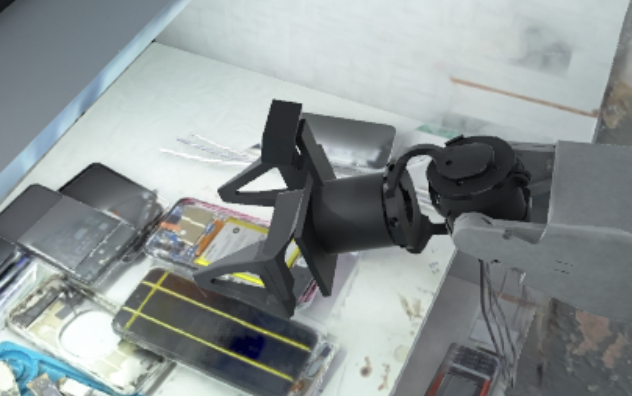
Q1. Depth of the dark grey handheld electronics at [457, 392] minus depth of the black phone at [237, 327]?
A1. by 20.9 cm

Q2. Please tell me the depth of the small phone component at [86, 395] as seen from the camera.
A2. Somewhere near 78.9 cm.

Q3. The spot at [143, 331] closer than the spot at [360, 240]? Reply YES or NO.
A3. NO

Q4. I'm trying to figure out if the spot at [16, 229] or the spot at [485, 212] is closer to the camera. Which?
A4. Looks like the spot at [485, 212].

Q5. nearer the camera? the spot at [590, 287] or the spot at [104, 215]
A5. The spot at [590, 287].

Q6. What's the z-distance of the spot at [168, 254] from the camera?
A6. Depth: 89.5 cm.

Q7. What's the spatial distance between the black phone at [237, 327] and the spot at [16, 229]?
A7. Around 24.6 cm.

